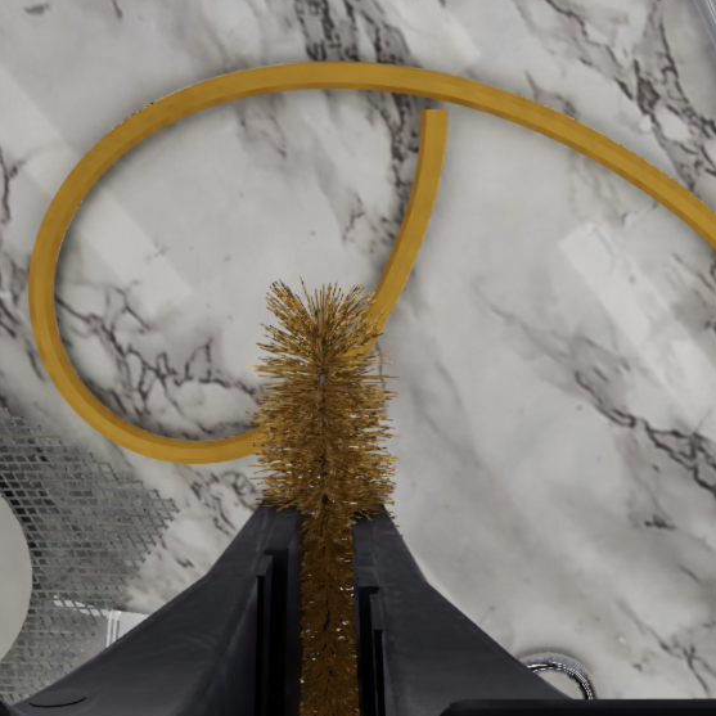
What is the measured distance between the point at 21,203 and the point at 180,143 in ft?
0.15

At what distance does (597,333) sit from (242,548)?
0.471 feet

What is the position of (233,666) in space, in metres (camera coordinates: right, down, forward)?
(-0.013, 0.031, 0.092)

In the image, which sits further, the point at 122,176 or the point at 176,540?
the point at 176,540

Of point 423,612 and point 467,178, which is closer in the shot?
point 423,612

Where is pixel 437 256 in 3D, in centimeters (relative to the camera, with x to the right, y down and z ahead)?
(2.0, -2.6, 23.2)

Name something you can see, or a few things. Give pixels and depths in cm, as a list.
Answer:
- brown bristle test tube brush [338, 670]: 14.3 cm
- silver metal utensil [562, 667]: 25.6 cm
- yellow rubber tube [205, 90]: 21.7 cm

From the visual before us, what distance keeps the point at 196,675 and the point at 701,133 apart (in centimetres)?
19.0

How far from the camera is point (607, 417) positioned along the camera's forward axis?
0.24m

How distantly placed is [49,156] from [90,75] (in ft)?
0.08

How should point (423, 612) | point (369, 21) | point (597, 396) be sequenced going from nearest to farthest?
point (423, 612) → point (369, 21) → point (597, 396)

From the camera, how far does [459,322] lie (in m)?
0.24

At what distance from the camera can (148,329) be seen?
0.790 ft

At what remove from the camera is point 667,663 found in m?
0.26

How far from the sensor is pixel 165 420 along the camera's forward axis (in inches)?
9.74

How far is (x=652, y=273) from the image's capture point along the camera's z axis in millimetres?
231

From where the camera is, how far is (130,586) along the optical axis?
0.26 meters

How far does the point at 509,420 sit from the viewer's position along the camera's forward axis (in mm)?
243
